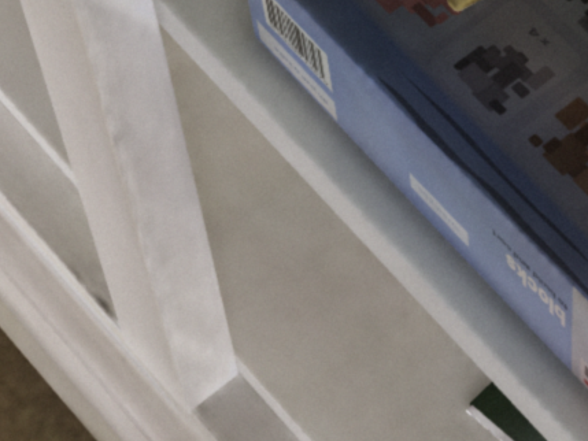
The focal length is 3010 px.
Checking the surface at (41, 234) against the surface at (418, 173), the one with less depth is the surface at (418, 173).
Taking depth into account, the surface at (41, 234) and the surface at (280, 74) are 0.34 m apart.
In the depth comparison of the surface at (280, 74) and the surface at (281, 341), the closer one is the surface at (280, 74).
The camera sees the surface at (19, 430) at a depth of 1.36 m.
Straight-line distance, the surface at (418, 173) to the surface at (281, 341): 0.34 m.
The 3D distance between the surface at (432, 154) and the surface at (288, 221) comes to 0.38 m.
